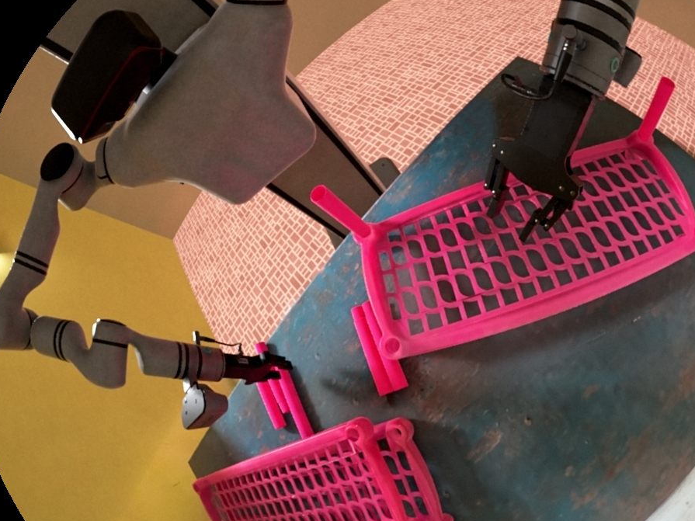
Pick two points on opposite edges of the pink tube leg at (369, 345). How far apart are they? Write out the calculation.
Real size ≈ 16.7 cm
Edges: (355, 306), (386, 393)
Apparent size = √((386 − 355)² + (393 − 306)²) = 92 px
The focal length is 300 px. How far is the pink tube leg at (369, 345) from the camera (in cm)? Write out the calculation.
Distance from the camera = focal length × real size / apparent size = 300 × 16.7 / 92 = 54.5 cm
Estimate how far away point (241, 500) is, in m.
0.534
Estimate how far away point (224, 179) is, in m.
0.388
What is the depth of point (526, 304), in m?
0.389
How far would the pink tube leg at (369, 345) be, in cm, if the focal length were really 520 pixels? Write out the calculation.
Distance from the camera = focal length × real size / apparent size = 520 × 16.7 / 92 = 94.4 cm
